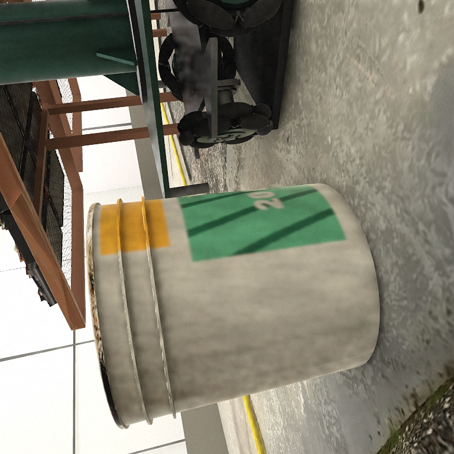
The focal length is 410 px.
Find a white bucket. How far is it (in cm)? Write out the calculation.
Pixel: (238, 325)
Edge pixels: (91, 319), (375, 271)
Size in pixels = √((375 − 91)² + (319 − 271)²) = 288 px
Physical size ≈ 36.2 cm
Distance = focal length × physical size ÷ size in pixels = 410 × 36.2 ÷ 288 = 51.5 cm
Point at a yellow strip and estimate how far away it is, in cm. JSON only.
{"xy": [255, 434], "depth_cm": 163.7}
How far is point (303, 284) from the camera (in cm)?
52.8
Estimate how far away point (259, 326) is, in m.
0.516
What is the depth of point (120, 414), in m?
0.520
